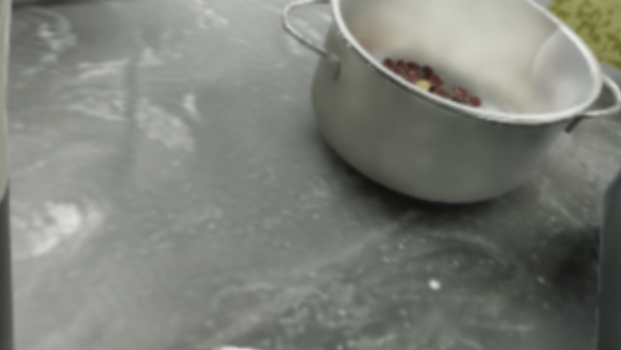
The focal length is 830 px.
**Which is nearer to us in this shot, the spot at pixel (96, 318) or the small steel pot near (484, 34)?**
The spot at pixel (96, 318)

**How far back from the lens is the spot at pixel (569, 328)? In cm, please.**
About 33.4 cm

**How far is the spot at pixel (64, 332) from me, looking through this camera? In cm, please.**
About 26.7 cm

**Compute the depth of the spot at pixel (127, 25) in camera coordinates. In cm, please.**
About 40.6 cm

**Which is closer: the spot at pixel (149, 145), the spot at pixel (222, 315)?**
The spot at pixel (222, 315)

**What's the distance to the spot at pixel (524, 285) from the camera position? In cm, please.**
About 34.5 cm

